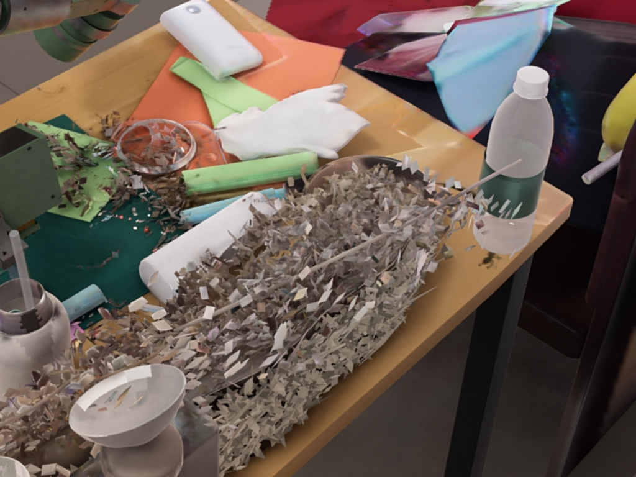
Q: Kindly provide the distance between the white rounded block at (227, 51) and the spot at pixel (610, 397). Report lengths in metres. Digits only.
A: 0.9
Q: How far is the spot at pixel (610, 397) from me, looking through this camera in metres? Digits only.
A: 1.8
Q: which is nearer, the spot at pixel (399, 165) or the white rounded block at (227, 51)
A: spot at pixel (399, 165)
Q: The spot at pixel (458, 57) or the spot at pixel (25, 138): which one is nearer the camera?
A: spot at pixel (25, 138)
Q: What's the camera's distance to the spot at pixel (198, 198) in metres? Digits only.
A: 1.2
